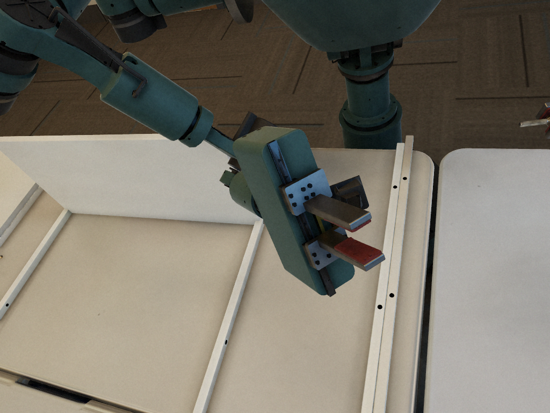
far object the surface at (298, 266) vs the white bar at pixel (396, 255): the white bar at pixel (396, 255)
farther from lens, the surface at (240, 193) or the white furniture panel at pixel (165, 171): the white furniture panel at pixel (165, 171)
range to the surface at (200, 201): 0.806 m
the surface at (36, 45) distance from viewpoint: 0.377 m
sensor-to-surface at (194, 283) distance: 0.782 m
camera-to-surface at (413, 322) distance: 0.636 m
